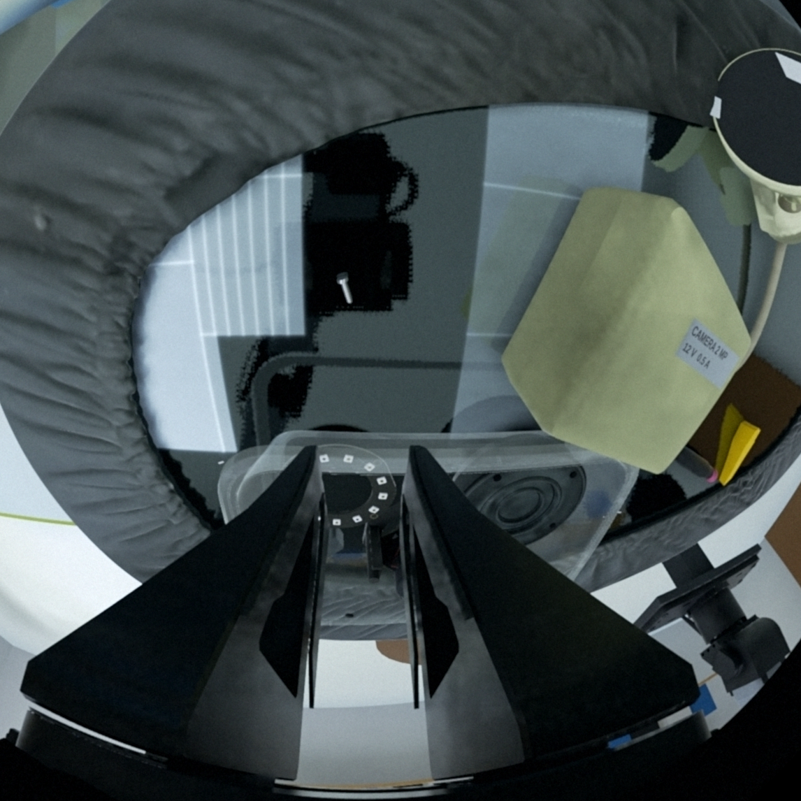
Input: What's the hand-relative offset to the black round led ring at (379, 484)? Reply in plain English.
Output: 7 millimeters right, 68 millimeters down and 57 millimeters forward, relative to the hand.
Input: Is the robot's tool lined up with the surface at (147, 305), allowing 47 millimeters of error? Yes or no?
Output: No
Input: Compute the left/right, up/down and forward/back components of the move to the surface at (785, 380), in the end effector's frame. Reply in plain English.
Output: Measured from the fingertips in the gripper's own frame, the surface at (785, 380) lies 330 millimeters right, 34 millimeters down and 83 millimeters forward.
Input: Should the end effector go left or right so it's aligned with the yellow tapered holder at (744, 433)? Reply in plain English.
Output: I'd say right.
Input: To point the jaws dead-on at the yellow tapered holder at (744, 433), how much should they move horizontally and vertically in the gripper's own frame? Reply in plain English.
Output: To center the yellow tapered holder at (744, 433) on the tool axis, the gripper moves 278 millimeters right and 70 millimeters down.
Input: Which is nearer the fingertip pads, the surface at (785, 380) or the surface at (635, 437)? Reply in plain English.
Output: Looks like the surface at (635, 437).
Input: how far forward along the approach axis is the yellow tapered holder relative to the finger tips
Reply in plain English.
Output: Approx. 71 millimeters.
